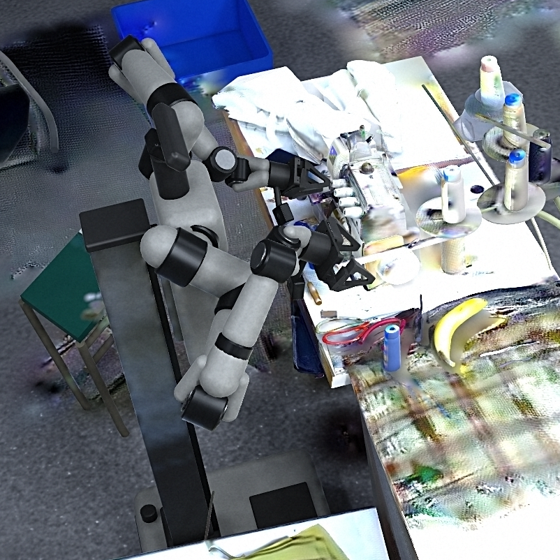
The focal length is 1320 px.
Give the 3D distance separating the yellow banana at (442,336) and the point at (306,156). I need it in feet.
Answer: approximately 2.5 ft
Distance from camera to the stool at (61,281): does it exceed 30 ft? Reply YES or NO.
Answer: NO
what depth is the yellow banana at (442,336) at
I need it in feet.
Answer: approximately 9.0 ft
